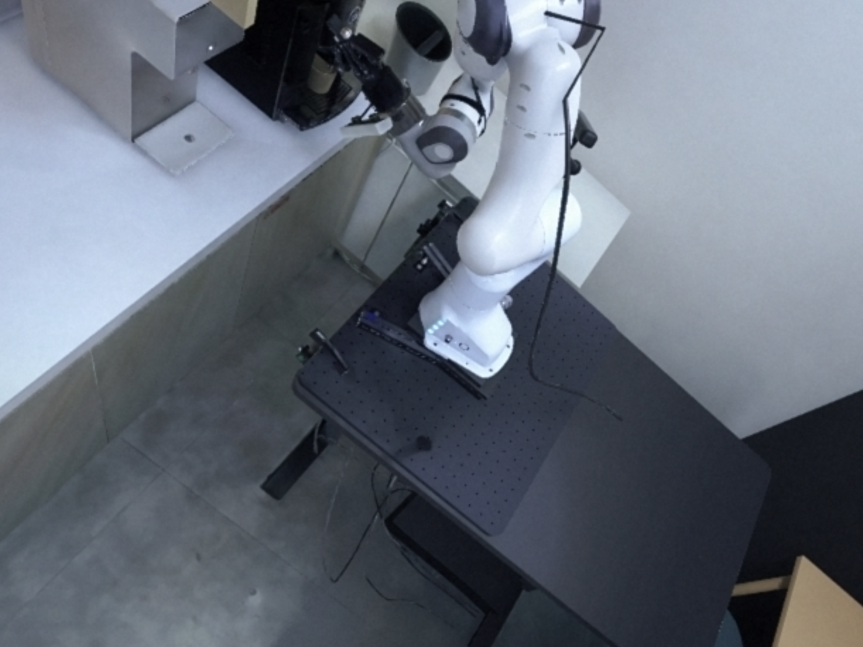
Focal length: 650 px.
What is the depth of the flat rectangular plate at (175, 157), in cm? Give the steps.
Real size: about 9.9 cm
Edges: (173, 118), (199, 156)
Size in pixels = sqrt((199 - 173)^2 + (156 - 118)^2) = 46 px
Depth = focal length * real size / size in pixels = 650 * 9.9 / 46 = 139.9 cm
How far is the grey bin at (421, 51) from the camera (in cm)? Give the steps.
Real size: about 16.7 cm
Edges: (391, 32), (443, 65)
Size in pixels = sqrt((443 - 391)^2 + (65 - 32)^2) = 62 px
Depth = focal length * real size / size in pixels = 650 * 16.7 / 62 = 175.1 cm
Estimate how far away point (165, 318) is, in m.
1.472
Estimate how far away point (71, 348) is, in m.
1.170
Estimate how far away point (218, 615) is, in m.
1.889
